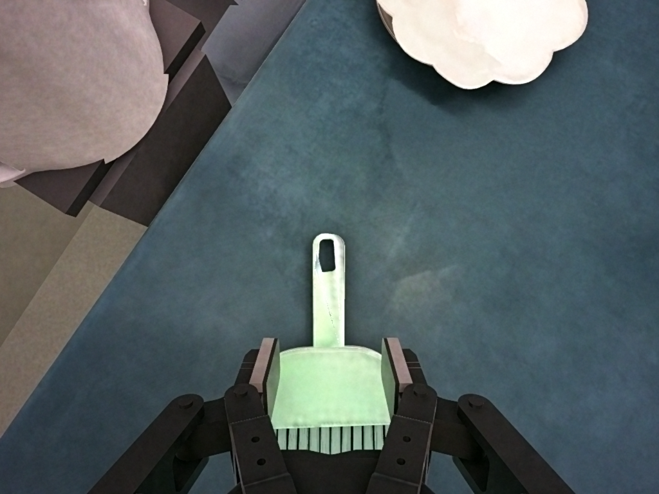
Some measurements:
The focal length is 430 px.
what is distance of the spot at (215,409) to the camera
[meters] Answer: ~0.154 metres
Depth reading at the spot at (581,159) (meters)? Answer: ~0.315 metres
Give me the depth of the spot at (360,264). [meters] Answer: ~0.305 metres
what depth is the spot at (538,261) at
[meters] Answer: ~0.305 metres
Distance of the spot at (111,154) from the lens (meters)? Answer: ~0.303 metres
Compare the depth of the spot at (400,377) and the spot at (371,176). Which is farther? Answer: the spot at (371,176)
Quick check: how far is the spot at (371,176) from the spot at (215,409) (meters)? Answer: ~0.206 metres
